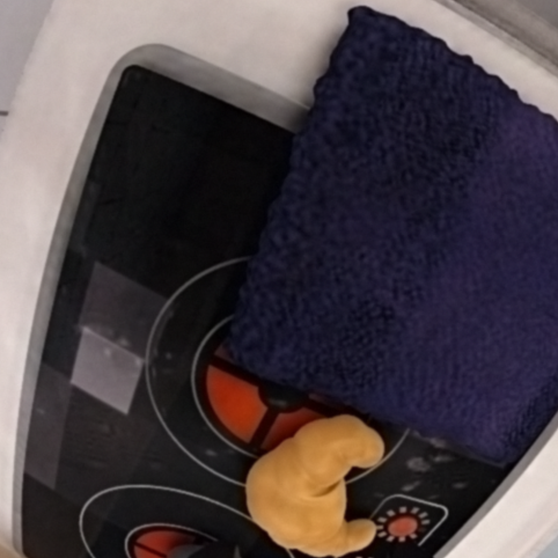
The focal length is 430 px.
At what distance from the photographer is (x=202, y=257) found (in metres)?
0.127

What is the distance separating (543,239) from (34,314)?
6.52 inches

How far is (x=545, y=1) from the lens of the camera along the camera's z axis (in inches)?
5.72

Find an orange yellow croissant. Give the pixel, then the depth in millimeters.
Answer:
(308, 470), 123 millimeters

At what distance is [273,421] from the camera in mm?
140

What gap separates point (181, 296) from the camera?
0.131m

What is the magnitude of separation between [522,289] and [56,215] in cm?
14.5

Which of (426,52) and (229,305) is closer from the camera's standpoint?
(426,52)

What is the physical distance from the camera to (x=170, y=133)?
0.386 ft

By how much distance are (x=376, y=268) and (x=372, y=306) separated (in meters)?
0.011

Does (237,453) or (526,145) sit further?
(237,453)

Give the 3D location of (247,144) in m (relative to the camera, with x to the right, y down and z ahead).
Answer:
(-0.009, -0.037, 0.116)

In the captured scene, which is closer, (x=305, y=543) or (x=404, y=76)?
(x=404, y=76)

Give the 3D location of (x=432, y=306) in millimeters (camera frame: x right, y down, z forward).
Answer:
(41, 7, 110)

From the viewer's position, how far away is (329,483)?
0.126m

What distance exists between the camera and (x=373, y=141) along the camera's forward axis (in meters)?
0.099

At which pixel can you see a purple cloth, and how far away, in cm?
(394, 299), 11.1 cm

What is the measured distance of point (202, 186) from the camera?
121 millimetres

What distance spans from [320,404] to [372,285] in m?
0.048
